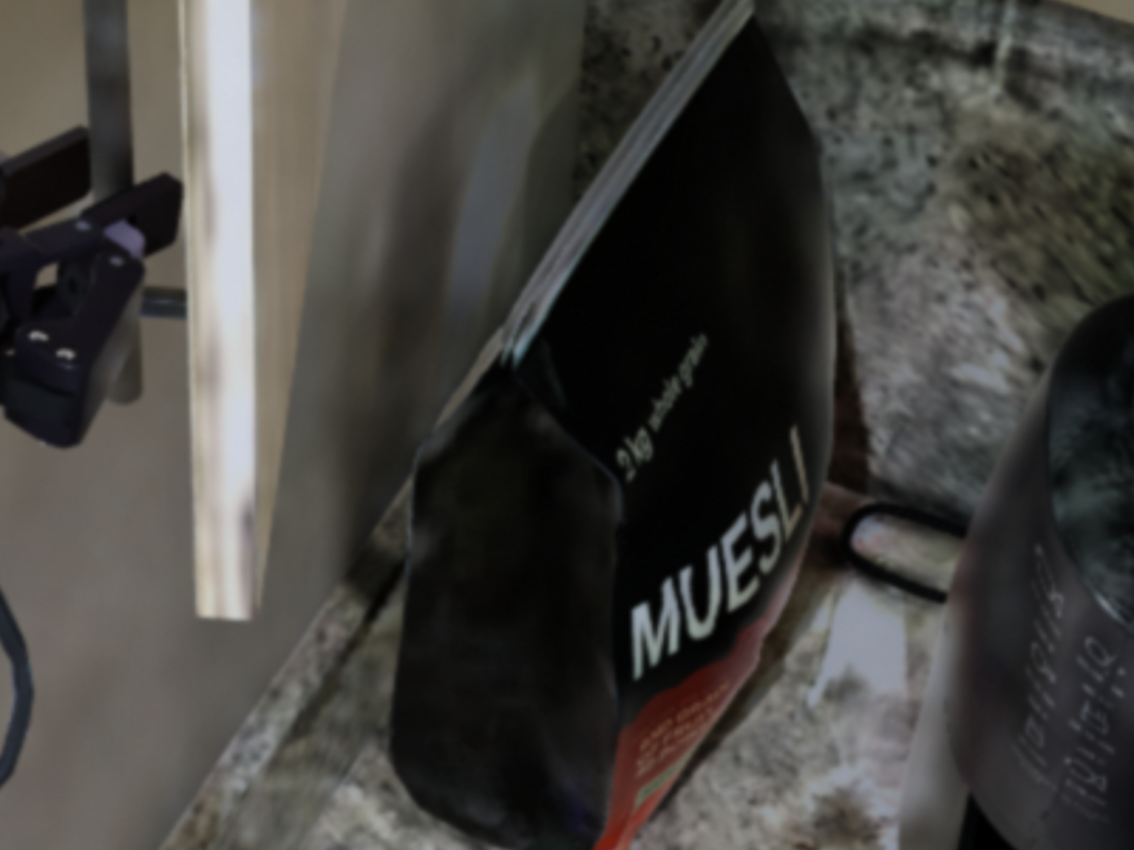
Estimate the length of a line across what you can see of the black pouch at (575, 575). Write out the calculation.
Actual size ≈ 34.7 cm
Edges: (423, 810), (824, 193)
Apparent size = sqrt((824 - 423)^2 + (810 - 193)^2) = 736 px
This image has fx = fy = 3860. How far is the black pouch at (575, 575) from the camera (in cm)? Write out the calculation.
Distance from the camera = focal length * actual size / apparent size = 3860 * 34.7 / 736 = 182.0 cm
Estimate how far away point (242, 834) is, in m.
1.732
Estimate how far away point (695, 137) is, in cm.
174.1
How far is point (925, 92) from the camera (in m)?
1.779
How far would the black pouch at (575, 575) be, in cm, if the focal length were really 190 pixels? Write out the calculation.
Distance from the camera = focal length * actual size / apparent size = 190 * 34.7 / 736 = 9.0 cm
